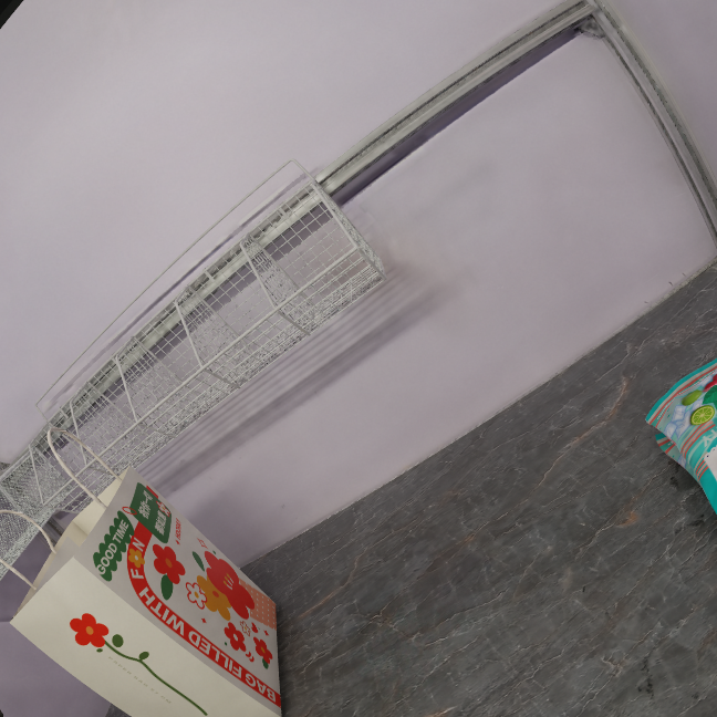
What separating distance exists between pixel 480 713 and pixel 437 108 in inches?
24.69

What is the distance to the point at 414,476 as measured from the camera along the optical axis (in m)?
0.721

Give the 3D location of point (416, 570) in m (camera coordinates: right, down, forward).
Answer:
(0.067, 0.228, 0.547)

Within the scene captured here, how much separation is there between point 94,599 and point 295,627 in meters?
0.270

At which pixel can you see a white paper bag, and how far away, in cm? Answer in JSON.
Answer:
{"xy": [106, 619], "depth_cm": 40.7}

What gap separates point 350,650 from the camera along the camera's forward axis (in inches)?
19.54

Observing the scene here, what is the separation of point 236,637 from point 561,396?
1.579 feet

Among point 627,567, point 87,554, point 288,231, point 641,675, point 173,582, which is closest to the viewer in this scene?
point 641,675

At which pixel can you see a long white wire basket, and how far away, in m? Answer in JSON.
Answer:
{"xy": [112, 356], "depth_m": 0.698}

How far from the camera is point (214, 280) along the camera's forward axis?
2.178 ft

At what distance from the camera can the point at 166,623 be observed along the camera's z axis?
42.6 centimetres

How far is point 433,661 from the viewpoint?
0.420 metres

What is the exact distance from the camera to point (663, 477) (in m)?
0.426

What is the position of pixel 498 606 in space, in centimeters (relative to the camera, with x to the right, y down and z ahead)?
(13.0, 21.7, 43.1)

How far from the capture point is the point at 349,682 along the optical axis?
1.492ft

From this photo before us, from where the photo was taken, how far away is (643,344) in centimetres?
61.3

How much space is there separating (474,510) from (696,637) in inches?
12.26

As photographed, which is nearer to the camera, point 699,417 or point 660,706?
point 660,706

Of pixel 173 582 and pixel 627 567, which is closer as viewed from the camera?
pixel 627 567
